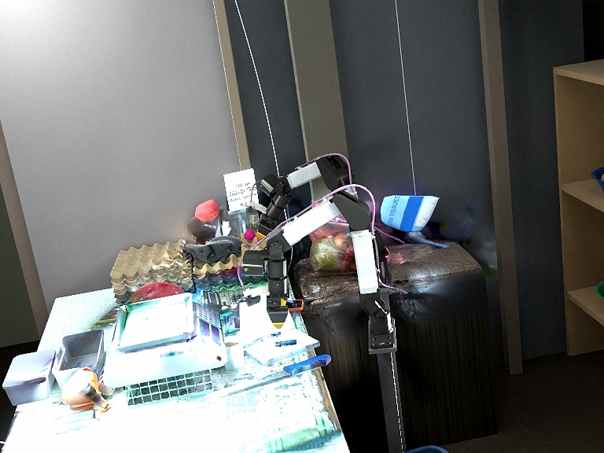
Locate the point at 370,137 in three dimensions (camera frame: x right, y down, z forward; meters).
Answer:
(0.285, -0.369, 3.488)

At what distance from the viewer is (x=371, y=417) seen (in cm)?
323.5

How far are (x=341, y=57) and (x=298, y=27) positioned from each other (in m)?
0.261

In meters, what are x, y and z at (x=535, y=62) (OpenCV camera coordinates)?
(0.970, -0.682, 3.505)

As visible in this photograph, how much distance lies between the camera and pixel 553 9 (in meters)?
3.454

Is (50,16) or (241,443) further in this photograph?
(50,16)

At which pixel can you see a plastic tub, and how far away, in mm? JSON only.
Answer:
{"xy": [34, 378], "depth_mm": 2445}

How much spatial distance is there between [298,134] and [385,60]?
0.464 meters

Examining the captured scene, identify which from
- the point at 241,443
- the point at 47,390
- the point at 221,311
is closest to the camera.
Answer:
the point at 241,443

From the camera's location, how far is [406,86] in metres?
3.451

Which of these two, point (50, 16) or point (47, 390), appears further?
point (50, 16)

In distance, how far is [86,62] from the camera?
10.219 ft

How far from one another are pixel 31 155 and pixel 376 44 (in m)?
1.414

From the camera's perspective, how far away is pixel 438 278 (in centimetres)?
316.7

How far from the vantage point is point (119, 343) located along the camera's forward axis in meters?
2.303

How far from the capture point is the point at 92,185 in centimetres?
324.3

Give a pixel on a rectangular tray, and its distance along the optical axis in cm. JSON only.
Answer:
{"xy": [160, 328], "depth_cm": 237.2}

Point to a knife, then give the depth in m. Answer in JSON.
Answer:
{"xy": [319, 362], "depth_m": 2.415}

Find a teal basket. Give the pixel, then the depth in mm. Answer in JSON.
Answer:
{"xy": [127, 388], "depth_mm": 2400}

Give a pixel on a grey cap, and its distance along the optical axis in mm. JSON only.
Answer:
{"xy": [224, 243], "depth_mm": 3163}

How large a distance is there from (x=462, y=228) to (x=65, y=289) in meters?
1.685

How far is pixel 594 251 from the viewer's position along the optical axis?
3733 millimetres
